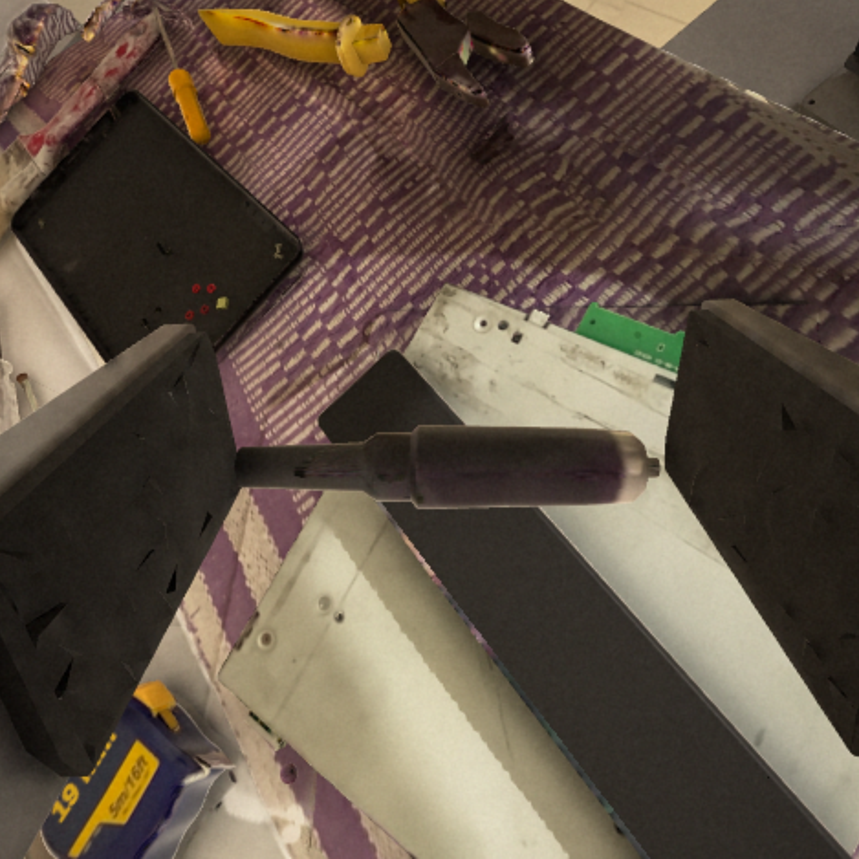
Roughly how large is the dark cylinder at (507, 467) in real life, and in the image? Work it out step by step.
Physical size: about 5.9 cm
Edges: (234, 467), (660, 467)
Size in pixels = 660 - 234 = 426 px
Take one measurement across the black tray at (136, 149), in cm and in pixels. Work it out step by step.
Physical size: about 12.3 cm
Edges: (78, 323), (222, 166)
Size in pixels = sqrt((222 - 78)^2 + (323 - 166)^2) = 213 px
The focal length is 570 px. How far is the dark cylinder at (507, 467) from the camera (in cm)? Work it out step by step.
Distance = focal length * physical size / size in pixels = 570 * 5.9 / 426 = 7.9 cm
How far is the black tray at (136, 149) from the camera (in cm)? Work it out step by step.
Distance = focal length * physical size / size in pixels = 570 * 12.3 / 213 = 32.9 cm
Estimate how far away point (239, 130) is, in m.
0.341
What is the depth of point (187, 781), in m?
0.214
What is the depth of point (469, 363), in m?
0.200
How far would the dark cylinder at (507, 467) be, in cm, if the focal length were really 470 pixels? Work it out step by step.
Distance = focal length * physical size / size in pixels = 470 * 5.9 / 426 = 6.5 cm
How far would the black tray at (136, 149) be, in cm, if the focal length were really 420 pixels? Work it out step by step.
Distance = focal length * physical size / size in pixels = 420 * 12.3 / 213 = 24.3 cm
